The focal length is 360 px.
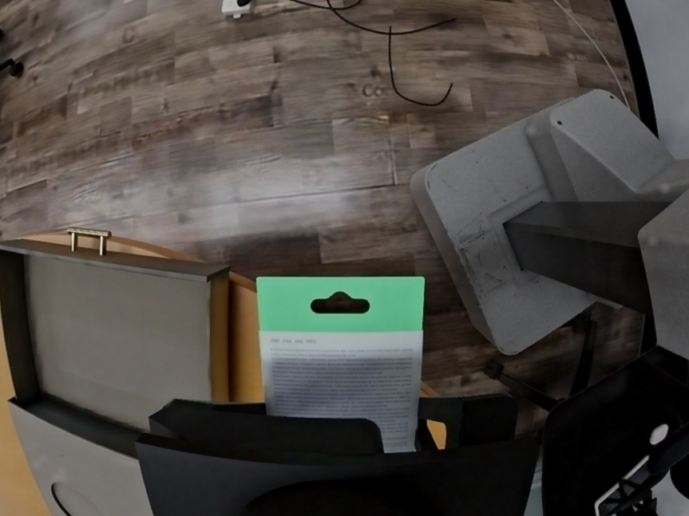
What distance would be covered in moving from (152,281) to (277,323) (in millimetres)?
155

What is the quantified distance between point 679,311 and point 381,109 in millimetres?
866

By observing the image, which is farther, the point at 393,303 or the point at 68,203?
the point at 68,203

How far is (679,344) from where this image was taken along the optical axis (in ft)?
0.897

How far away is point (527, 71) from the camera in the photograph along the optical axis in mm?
908

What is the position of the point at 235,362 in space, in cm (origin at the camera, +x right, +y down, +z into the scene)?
(-8.4, 8.1, 25.8)

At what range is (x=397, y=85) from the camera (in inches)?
36.42

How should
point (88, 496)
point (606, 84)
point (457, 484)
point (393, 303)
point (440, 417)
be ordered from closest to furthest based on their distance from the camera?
point (457, 484) < point (440, 417) < point (393, 303) < point (88, 496) < point (606, 84)

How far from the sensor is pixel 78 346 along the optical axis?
25.6 centimetres

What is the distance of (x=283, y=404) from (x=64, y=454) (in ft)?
0.879

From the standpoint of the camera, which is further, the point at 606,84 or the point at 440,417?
the point at 606,84

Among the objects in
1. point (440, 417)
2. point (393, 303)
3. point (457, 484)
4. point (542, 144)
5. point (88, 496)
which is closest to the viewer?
point (457, 484)

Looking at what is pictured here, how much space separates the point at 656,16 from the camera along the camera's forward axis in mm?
658

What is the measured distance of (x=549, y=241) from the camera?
552 mm

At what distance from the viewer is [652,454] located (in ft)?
1.217

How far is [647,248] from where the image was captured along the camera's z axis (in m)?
0.289

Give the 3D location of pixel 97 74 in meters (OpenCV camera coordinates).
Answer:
(-0.866, -0.632, 0.915)

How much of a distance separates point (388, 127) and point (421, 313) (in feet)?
2.920

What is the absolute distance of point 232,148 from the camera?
954 millimetres

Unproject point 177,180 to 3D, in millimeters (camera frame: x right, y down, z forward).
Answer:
(-500, -229, 967)

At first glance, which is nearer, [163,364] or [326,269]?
[163,364]

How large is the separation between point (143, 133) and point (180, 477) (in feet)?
3.759

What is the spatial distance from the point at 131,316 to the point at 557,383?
1286mm
